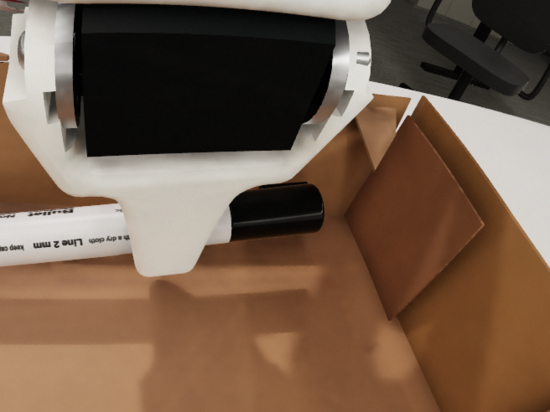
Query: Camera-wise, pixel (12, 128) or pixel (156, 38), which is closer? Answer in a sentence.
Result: The nearer one is pixel (156, 38).
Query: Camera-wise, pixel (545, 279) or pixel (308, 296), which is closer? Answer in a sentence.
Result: The nearer one is pixel (545, 279).
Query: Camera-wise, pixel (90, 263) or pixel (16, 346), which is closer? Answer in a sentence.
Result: The nearer one is pixel (16, 346).
